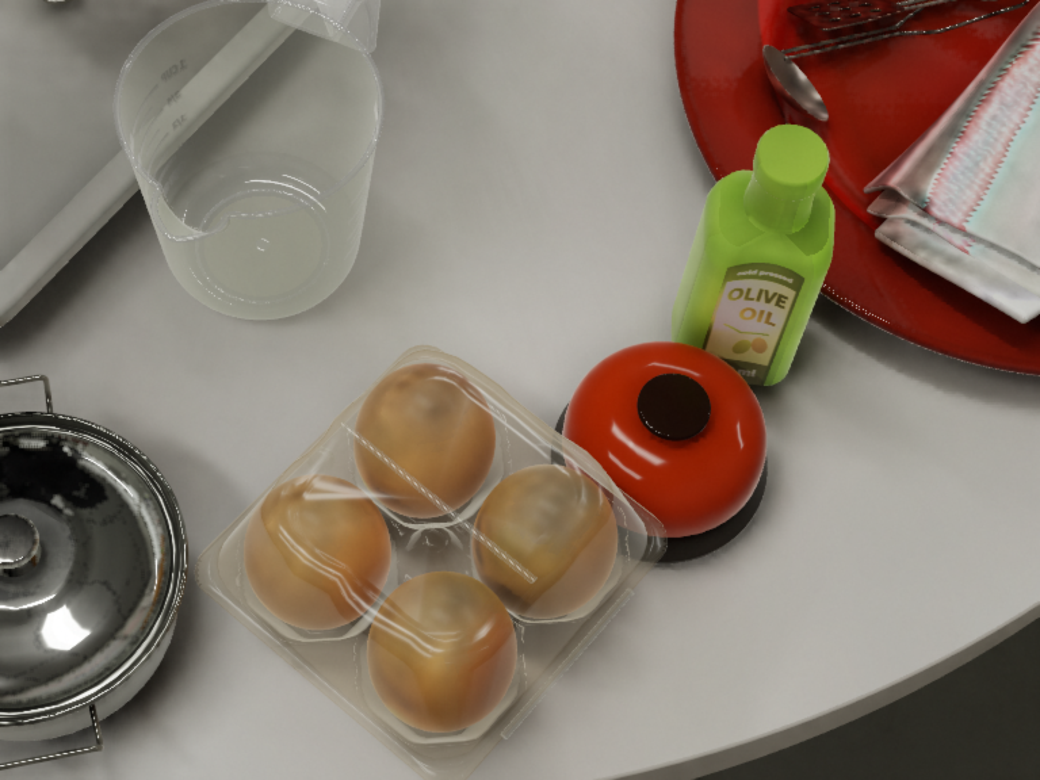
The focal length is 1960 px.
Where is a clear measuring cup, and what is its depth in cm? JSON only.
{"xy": [233, 137], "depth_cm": 67.2}
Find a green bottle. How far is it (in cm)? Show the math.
Location: (767, 249)
Edge pixels: (696, 230), (827, 271)
Apparent size = sqrt((827 - 696)^2 + (271 - 230)^2) = 137 px
Real size: about 4.4 cm
Distance = focal length * real size / apparent size = 1960 * 4.4 / 137 = 62.9 cm
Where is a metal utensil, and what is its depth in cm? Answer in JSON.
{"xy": [777, 64], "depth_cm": 71.0}
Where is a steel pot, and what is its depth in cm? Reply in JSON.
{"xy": [19, 731], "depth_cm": 57.7}
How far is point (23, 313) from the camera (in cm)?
65.8
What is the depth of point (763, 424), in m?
0.623
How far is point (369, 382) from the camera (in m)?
0.655
